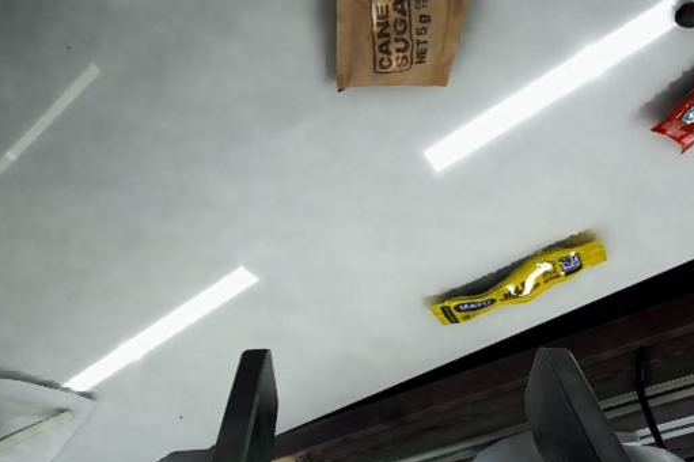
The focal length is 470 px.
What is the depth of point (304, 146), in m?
0.225
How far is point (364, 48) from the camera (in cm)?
18.3
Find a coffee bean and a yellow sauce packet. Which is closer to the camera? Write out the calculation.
Coffee bean: pixel (690, 16), depth ≈ 18.4 cm
Yellow sauce packet: pixel (528, 284), depth ≈ 28.5 cm
Compare the depths: 18.4 < 28.5
Closer to the camera: coffee bean
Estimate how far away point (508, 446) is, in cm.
43.9
